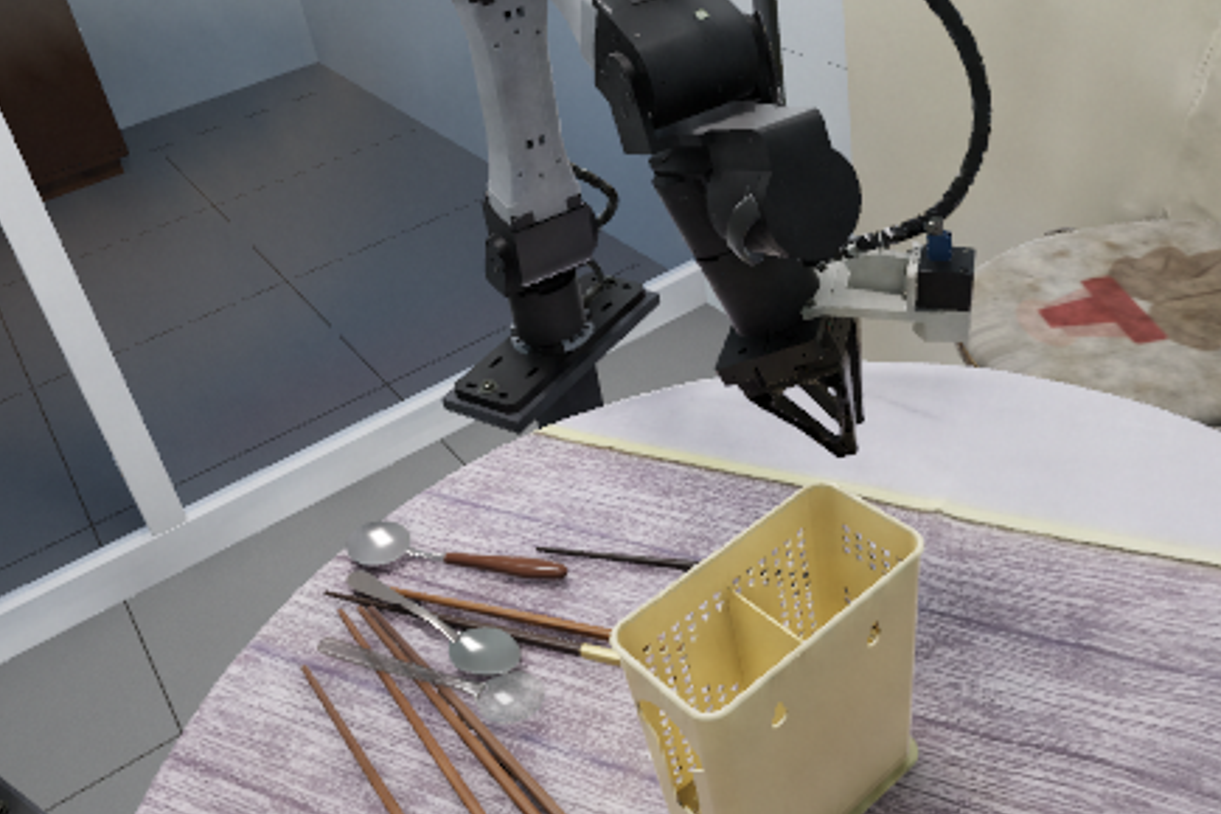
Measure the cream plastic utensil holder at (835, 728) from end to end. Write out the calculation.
Physical size ≈ 17.8 cm
Edge pixels: (662, 793), (923, 544)
Size in the image = √((923 - 662)² + (793 - 544)²) = 361 px
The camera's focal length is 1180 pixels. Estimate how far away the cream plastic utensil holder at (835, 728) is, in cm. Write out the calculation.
Distance from the camera = focal length × physical size / size in the image = 1180 × 17.8 / 361 = 58.2 cm
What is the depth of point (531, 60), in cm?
85.5
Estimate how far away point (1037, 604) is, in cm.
72.3
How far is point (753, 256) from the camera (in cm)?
61.7
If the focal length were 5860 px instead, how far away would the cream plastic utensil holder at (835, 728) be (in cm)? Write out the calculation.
Distance from the camera = focal length × physical size / size in the image = 5860 × 17.8 / 361 = 288.9 cm
